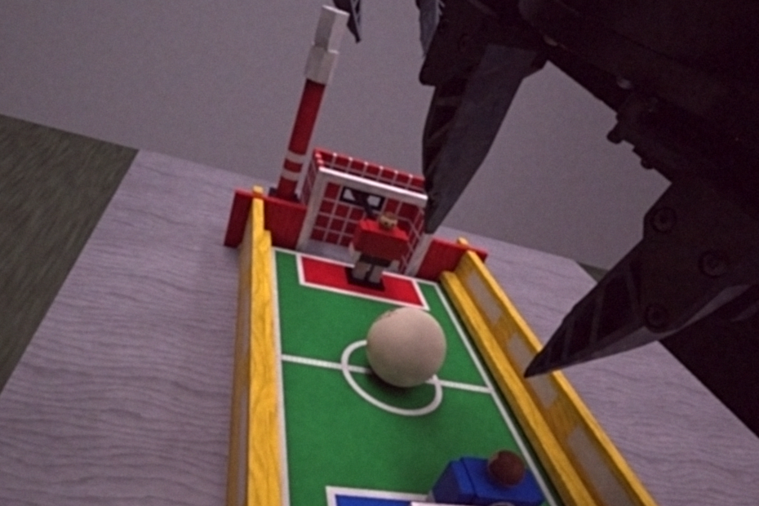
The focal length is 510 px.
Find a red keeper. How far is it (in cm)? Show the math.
Location: (370, 240)
Opposite edges: (363, 287), (390, 212)
Span in pixels = √((390 − 363)² + (287 − 212)²) = 80 px
Physical span ≈ 5.2 cm
Depth = focal length × physical span / span in pixels = 510 × 5.2 / 80 = 33.1 cm
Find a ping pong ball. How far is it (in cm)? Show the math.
Location: (407, 342)
Opposite edges: (377, 318), (434, 374)
Span in pixels = √((434 − 377)² + (374 − 318)²) = 80 px
Physical span ≈ 3.8 cm
Depth = focal length × physical span / span in pixels = 510 × 3.8 / 80 = 24.2 cm
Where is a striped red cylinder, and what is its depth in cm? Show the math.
Location: (294, 149)
Opposite edges: (284, 199), (316, 81)
Span in pixels = √((316 − 284)² + (199 − 81)²) = 122 px
Physical span ≈ 7.6 cm
Depth = focal length × physical span / span in pixels = 510 × 7.6 / 122 = 31.8 cm
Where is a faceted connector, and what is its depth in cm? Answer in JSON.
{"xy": [330, 45], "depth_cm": 28.8}
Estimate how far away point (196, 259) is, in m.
0.32
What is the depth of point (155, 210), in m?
0.35
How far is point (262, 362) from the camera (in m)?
0.20
